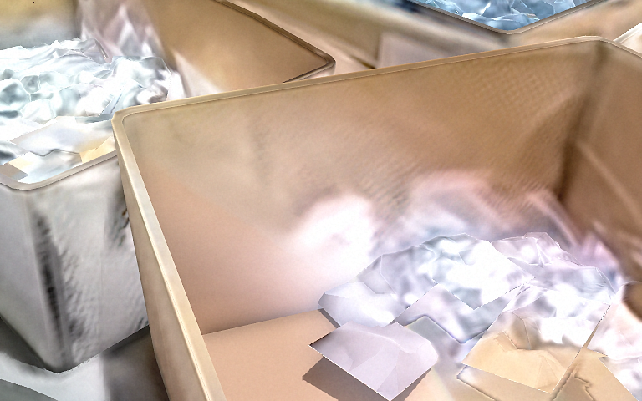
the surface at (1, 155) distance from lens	46.8 centimeters
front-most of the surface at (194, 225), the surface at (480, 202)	the surface at (194, 225)
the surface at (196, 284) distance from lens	36.5 centimeters
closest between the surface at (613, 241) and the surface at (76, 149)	the surface at (613, 241)
